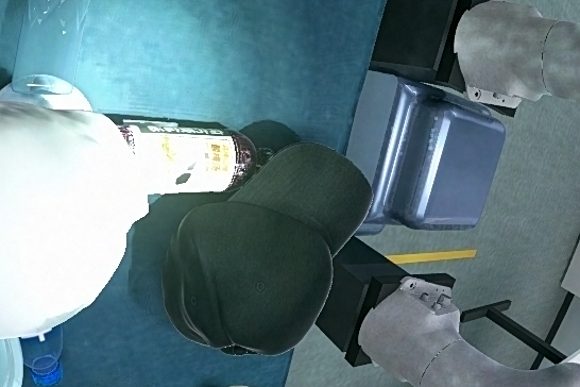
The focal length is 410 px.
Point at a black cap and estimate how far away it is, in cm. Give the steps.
Pixel: (289, 214)
Edges: (211, 346), (309, 141)
Apparent span = sqrt((309 - 211)^2 + (346 - 141)^2) = 227 px
True span: about 22.4 cm
Distance = focal length * true span / apparent span = 410 * 22.4 / 227 = 40.5 cm
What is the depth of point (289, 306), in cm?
38.8
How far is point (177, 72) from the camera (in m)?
0.369
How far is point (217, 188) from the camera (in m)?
0.396
